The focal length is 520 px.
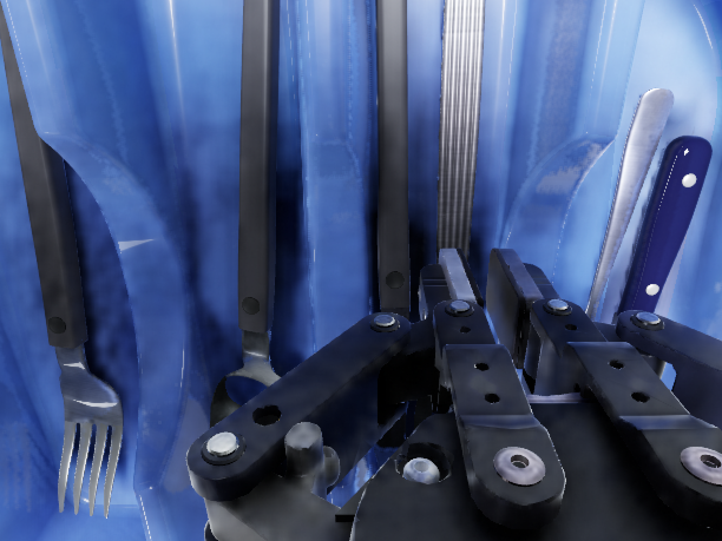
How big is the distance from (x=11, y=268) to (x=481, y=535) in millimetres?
196

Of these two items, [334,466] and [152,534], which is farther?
[152,534]

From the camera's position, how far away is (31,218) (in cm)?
17.6

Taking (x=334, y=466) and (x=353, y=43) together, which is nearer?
(x=334, y=466)

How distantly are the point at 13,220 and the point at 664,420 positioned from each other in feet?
0.679

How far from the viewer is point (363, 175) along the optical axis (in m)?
0.159

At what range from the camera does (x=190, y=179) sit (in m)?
0.180

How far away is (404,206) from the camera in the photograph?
0.175 metres

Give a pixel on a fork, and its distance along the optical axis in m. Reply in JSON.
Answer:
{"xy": [54, 265], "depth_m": 0.181}

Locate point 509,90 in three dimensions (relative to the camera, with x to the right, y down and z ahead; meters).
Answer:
(0.047, -0.058, 0.167)

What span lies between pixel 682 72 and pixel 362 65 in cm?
10.6

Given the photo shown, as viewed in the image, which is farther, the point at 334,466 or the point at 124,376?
the point at 124,376

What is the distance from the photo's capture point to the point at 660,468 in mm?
69

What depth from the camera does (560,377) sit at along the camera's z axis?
0.346ft

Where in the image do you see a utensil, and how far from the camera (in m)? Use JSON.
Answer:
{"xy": [258, 143], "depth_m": 0.164}

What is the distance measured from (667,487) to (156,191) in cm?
15.6

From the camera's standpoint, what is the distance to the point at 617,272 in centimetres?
19.3

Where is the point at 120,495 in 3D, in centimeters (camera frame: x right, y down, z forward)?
(-11.1, 10.5, 23.8)

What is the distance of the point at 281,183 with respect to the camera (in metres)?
0.180

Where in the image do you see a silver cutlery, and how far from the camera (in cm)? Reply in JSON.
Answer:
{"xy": [630, 173], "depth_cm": 17.5}
